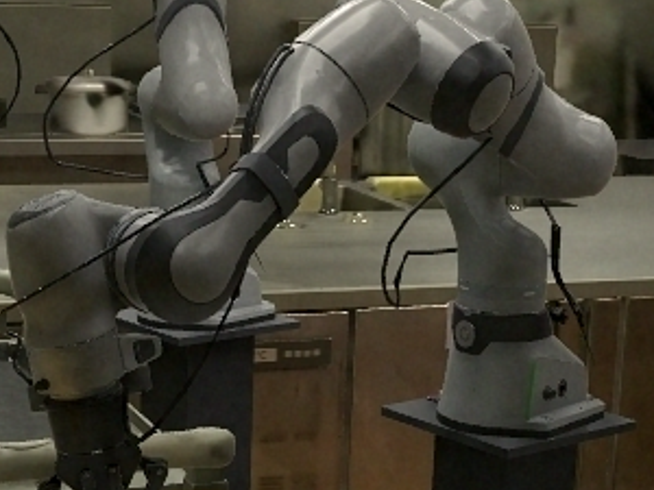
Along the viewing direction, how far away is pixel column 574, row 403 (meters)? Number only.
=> 2.18
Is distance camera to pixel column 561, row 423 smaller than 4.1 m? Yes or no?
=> yes
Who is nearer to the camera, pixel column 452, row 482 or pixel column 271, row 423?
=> pixel column 452, row 482
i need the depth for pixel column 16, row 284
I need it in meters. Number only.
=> 1.56
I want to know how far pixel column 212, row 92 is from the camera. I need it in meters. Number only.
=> 2.50
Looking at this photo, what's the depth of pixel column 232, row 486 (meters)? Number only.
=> 2.73
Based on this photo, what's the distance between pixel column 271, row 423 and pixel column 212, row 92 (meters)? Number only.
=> 1.23
